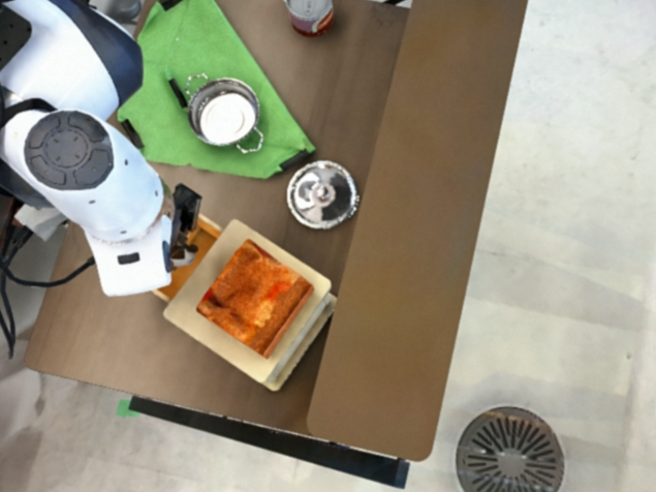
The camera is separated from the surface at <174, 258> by 1017 millimeters.
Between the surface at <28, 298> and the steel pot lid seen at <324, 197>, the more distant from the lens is the surface at <28, 298>.
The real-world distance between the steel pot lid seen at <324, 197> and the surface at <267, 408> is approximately 292 millimeters.
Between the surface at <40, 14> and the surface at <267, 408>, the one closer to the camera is the surface at <40, 14>.
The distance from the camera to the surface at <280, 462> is 1763 millimeters.
